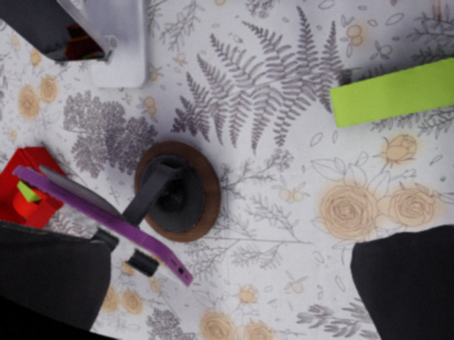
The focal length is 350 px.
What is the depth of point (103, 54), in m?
0.27
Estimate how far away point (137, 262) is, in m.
0.27
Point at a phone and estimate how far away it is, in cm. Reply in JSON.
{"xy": [144, 244], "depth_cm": 20.1}
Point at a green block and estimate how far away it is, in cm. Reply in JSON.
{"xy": [421, 80], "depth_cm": 19.9}
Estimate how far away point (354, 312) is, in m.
0.27
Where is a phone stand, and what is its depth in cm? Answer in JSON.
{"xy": [170, 169], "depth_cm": 29.3}
